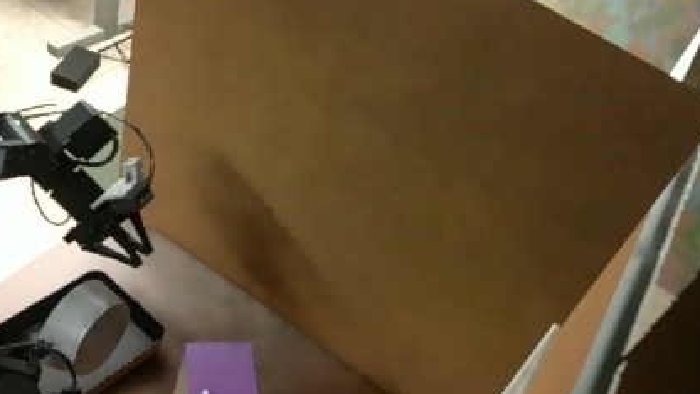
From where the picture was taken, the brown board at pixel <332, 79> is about 1.1 m away.
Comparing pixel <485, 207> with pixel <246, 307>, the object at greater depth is pixel <246, 307>.
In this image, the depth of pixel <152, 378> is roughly 1.3 m.
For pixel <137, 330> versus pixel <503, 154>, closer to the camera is pixel <503, 154>.
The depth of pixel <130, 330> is 1.3 m.
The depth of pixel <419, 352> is 1.3 m.
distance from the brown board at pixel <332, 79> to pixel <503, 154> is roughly 0.3 m
